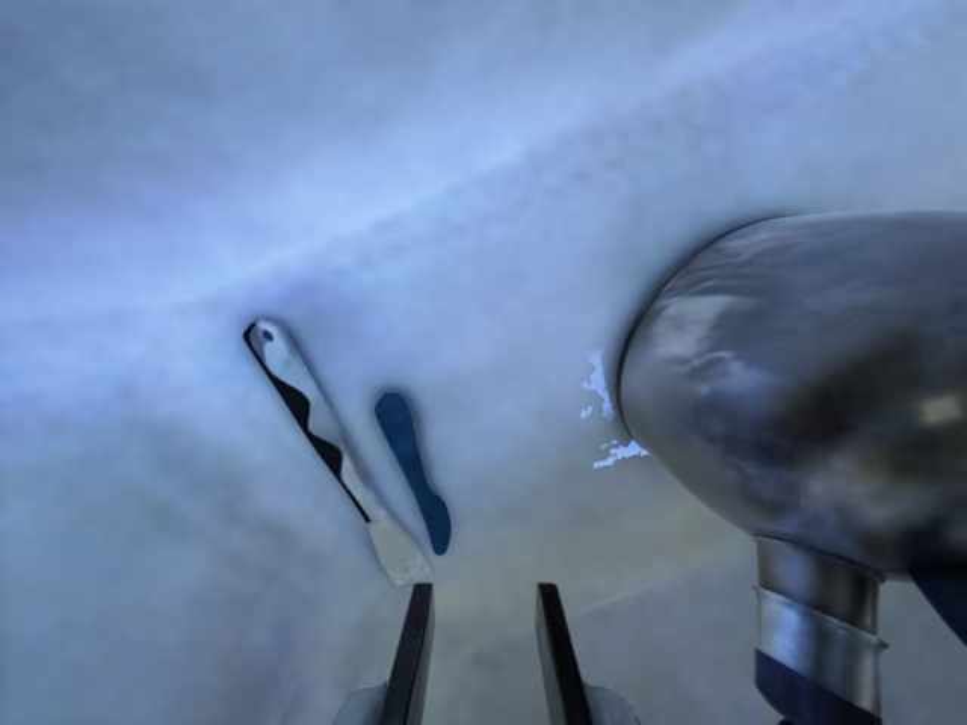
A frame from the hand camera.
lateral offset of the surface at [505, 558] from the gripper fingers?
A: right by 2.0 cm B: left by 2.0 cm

A: right by 2.0 cm

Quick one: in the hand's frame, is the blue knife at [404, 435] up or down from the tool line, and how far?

up by 1.8 cm

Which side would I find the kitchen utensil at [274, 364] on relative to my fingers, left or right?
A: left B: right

A: left

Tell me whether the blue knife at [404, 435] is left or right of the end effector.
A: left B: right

A: left

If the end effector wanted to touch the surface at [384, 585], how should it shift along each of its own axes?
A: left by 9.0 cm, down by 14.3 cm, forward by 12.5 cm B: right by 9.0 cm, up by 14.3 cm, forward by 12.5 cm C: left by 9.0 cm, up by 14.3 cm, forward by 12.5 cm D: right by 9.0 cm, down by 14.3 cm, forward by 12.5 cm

A: left by 9.0 cm, down by 14.3 cm, forward by 12.5 cm

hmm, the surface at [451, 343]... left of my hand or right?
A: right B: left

B: left

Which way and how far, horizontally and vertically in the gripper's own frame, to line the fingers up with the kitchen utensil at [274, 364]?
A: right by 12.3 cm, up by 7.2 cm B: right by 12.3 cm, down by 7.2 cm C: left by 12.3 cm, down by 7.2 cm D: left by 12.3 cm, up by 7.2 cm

D: left by 12.3 cm, up by 7.2 cm

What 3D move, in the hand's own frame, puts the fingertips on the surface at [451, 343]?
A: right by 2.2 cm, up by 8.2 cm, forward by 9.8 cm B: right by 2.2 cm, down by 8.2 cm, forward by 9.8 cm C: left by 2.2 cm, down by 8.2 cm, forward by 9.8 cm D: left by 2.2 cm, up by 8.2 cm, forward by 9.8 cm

D: left by 2.2 cm, up by 8.2 cm, forward by 9.8 cm

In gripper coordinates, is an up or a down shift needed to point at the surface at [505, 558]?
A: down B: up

A: down

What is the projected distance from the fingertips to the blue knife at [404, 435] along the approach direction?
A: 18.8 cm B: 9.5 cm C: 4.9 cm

B: 9.5 cm

